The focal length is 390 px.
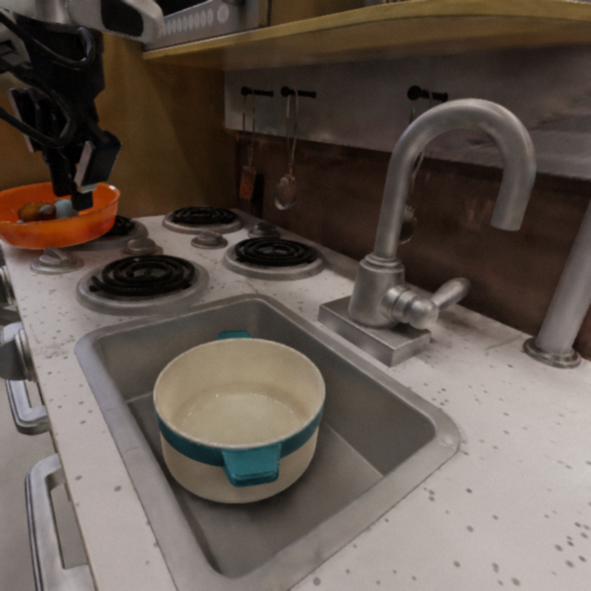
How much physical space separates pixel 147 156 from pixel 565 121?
22.33 inches

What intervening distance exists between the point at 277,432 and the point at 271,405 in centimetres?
3.3

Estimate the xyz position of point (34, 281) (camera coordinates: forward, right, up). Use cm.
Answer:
(40.6, -27.5, 1.5)

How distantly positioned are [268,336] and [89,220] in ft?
0.852

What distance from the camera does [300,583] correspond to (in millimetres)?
162

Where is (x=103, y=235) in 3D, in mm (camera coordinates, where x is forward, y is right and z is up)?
(512, -255, 80)

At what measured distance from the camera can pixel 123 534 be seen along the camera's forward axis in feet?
0.576

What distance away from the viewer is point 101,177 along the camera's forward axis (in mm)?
394

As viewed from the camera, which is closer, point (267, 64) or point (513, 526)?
point (513, 526)

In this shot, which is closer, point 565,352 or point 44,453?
point 565,352

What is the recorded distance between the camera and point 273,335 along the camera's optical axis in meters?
0.385

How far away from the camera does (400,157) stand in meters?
0.281

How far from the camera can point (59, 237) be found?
1.461 feet

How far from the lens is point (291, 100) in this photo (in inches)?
21.00

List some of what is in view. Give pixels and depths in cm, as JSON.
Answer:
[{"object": "tap spout", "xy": [508, 204], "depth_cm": 24.8}, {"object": "tap lever", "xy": [452, 295], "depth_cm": 31.6}, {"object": "faucet", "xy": [378, 278], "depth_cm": 31.0}, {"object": "white pot", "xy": [268, 400], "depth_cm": 35.3}, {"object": "hanging spoon", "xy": [286, 195], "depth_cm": 53.5}]

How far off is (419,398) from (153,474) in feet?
0.584

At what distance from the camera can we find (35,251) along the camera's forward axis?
0.482 m
